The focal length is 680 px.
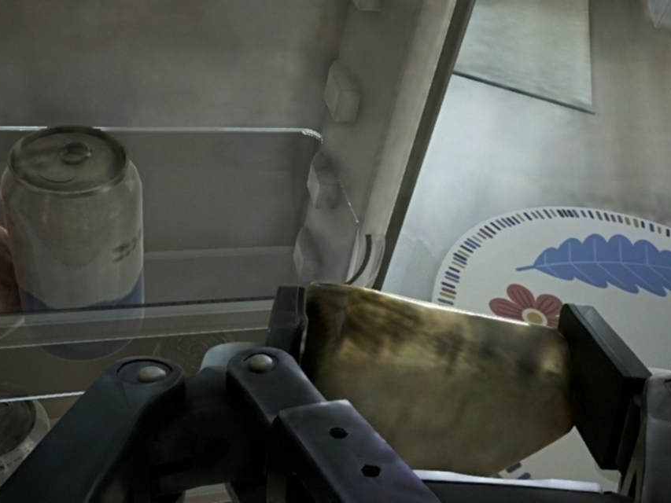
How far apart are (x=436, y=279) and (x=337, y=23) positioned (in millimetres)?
1776

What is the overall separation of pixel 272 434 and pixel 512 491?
0.035 metres

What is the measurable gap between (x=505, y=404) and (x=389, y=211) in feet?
0.747

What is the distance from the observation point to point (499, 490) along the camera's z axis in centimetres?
9.5

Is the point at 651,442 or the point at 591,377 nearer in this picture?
the point at 651,442

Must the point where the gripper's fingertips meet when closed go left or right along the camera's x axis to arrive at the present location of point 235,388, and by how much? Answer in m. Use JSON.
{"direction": "left", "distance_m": 0.040}

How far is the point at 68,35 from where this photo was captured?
33.7 cm

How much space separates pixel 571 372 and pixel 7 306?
31.4cm

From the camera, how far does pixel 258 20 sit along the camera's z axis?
14.01 inches

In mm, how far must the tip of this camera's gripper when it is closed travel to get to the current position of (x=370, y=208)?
194

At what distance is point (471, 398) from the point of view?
144 millimetres

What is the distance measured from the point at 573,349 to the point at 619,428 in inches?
0.98

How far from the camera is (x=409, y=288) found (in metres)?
2.059

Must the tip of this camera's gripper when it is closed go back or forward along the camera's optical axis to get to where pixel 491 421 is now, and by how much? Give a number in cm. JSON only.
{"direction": "back", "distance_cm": 2.9}

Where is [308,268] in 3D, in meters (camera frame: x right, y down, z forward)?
(-0.017, 0.011, 0.436)

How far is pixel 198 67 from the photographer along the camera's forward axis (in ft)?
1.205

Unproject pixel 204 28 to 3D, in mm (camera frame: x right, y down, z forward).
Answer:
(-68, -117, 352)

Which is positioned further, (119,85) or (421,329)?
(119,85)

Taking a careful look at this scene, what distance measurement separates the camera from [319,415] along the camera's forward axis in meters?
0.097

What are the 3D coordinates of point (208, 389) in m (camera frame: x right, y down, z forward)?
(-0.023, 0.024, 0.119)

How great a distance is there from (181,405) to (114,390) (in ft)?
0.040

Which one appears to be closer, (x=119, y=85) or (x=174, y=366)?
(x=174, y=366)

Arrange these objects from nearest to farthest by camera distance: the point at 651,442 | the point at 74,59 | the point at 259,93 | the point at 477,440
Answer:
1. the point at 651,442
2. the point at 477,440
3. the point at 74,59
4. the point at 259,93

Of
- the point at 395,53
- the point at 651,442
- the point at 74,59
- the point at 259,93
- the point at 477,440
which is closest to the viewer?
the point at 651,442

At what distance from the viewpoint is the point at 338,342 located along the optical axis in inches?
5.76

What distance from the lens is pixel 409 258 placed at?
2.161 metres

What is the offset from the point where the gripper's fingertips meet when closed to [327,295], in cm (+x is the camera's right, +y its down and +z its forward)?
(-2.4, -0.8, -1.1)
